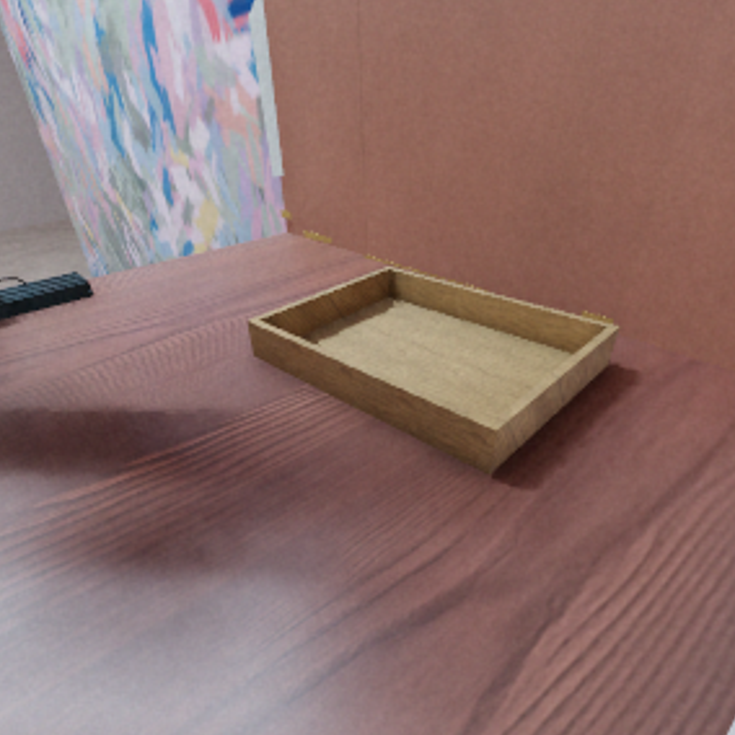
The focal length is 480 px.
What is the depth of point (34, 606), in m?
0.264
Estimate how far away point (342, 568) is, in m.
0.278
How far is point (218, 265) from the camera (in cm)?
74.2
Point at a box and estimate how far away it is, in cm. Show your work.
Position in the image: (464, 376)
Edges: (248, 320), (566, 403)
Size in the image = sqrt((566 - 248)^2 + (403 - 320)^2) = 329 px
True size: about 29.7 cm
Depth = focal length * true size / size in the image = 480 * 29.7 / 329 = 43.3 cm
